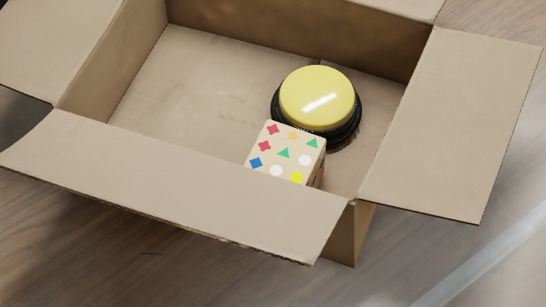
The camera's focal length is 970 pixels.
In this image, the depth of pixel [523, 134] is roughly 93.7 centimeters.
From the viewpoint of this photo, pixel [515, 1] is 102.8 centimeters away.
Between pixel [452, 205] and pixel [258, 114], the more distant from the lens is pixel [258, 114].
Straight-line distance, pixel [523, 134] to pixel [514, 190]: 6.5 centimeters.
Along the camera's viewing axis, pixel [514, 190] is 90.3 centimeters out.
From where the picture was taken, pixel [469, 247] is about 87.3 centimeters away.
